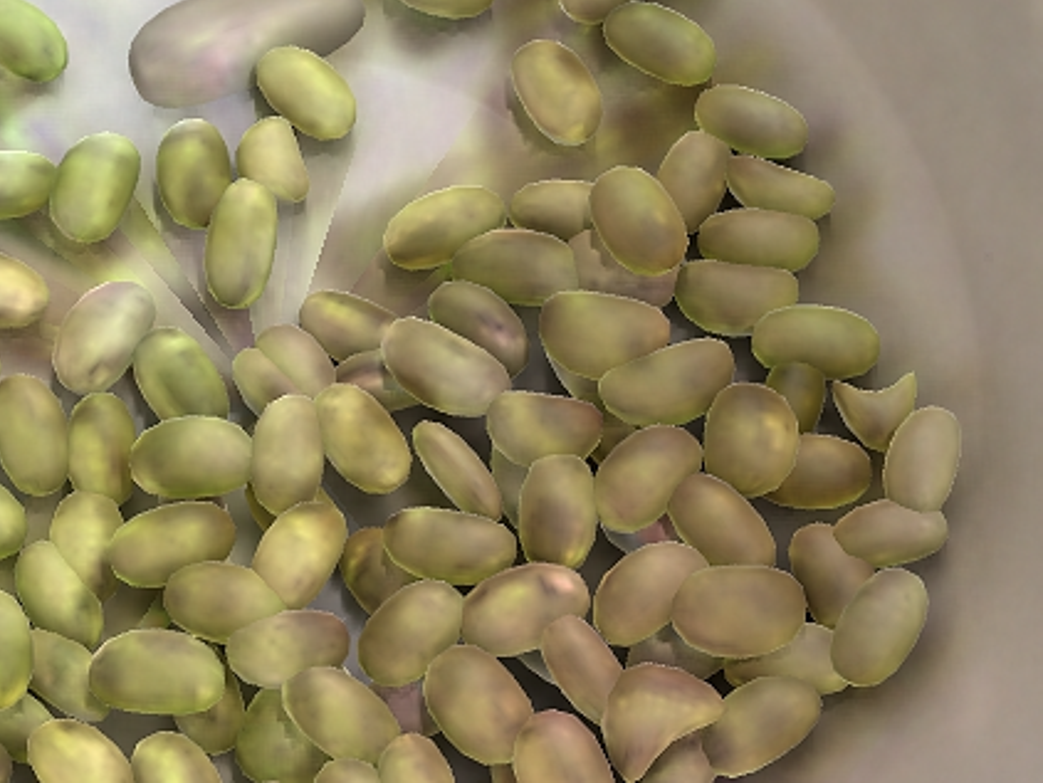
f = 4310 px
Q: What is the length of the shelled bean seen at <95, 213> at its widest or tallest, whichever is longer?
A: Approximately 1.1 cm
Q: Distance of the shelled bean seen at <95, 213> from the lens?
A: Approximately 41.8 cm
Q: How far away does the shelled beans seen at <705, 539> sit from the point where this was shot?
A: Approximately 39.3 cm
